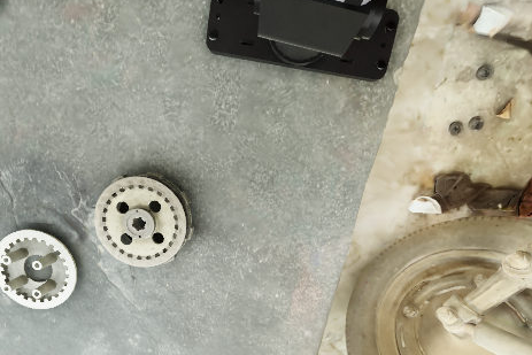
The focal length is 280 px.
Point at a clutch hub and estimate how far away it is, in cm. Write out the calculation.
Position in the image: (138, 209)
Edge pixels: (141, 184), (141, 255)
Apparent size = 255 - 184 = 71 px
Real size ≈ 8.6 cm
Distance = focal length · real size / apparent size = 280 · 8.6 / 71 = 33.9 cm
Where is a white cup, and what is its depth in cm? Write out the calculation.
Position in the image: (438, 207)
Edge pixels: (409, 203), (446, 203)
Apparent size = 446 - 409 = 37 px
Real size ≈ 7.8 cm
Distance = focal length · real size / apparent size = 280 · 7.8 / 37 = 59.0 cm
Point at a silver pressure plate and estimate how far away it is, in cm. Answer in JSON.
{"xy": [56, 292], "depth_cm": 37.6}
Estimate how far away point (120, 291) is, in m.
0.38
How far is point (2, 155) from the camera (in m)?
0.35
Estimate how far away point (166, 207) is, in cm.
32.5
